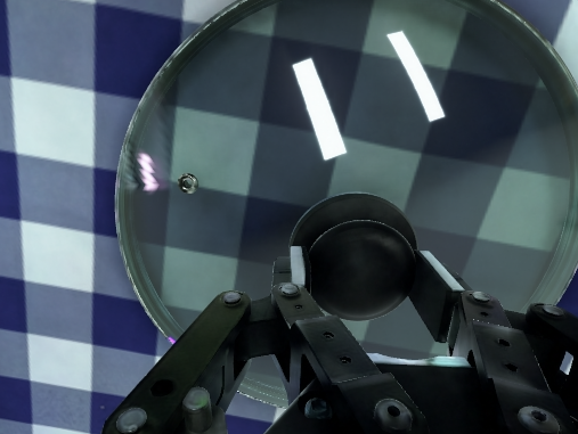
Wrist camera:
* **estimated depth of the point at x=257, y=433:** 25.7 centimetres
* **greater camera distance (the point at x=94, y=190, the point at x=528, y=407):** the point at x=94, y=190
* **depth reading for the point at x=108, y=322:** 22.8 centimetres
